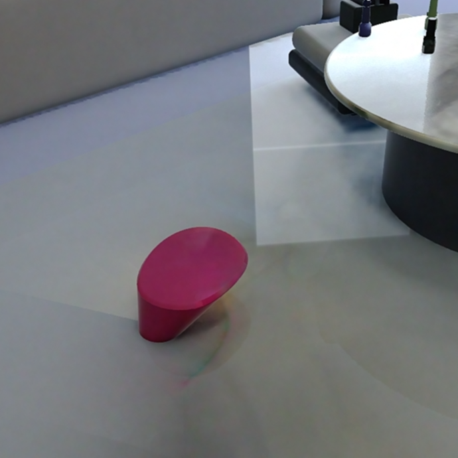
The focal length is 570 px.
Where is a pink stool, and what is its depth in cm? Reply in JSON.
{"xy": [176, 297], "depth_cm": 99.3}
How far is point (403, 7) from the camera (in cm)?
291.4
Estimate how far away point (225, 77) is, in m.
2.147
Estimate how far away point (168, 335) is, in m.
1.017
